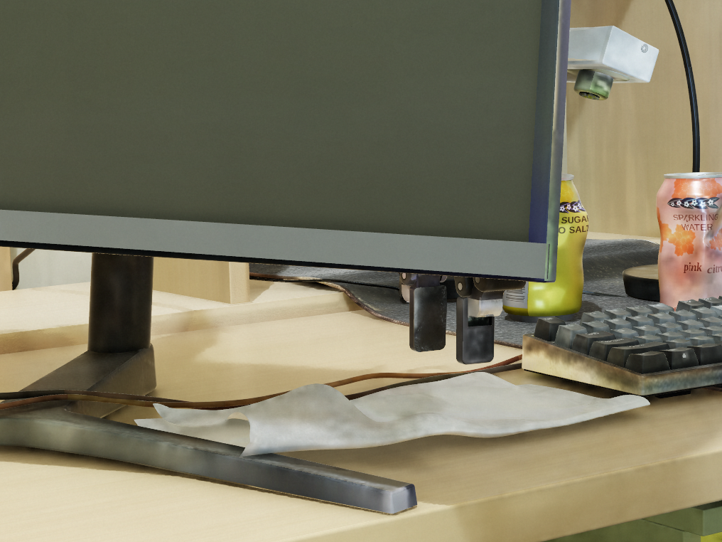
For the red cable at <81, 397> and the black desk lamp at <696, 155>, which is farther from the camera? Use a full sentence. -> Of the red cable at <81, 397> and the black desk lamp at <696, 155>, the more remote from the camera is the black desk lamp.
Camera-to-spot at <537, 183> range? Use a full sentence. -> Measured from the camera, the spot at <537, 183> is 0.799 m away.
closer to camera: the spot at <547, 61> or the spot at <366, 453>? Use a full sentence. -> The nearer to the camera, of the spot at <547, 61> and the spot at <366, 453>, is the spot at <547, 61>.
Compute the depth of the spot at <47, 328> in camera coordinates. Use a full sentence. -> Looking through the camera, the spot at <47, 328> is about 1.391 m away.
